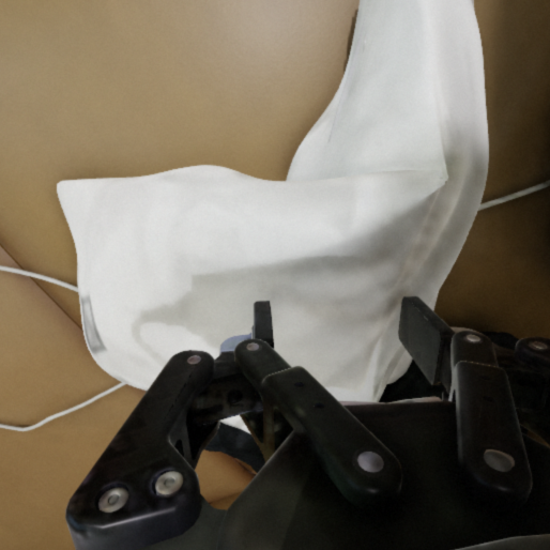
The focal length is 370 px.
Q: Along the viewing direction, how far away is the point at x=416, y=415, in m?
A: Maybe 0.091 metres.
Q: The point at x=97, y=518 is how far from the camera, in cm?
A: 6.5 centimetres from the camera.
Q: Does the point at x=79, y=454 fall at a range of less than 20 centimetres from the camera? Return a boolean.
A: false
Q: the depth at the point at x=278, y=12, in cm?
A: Roughly 20.3 centimetres.
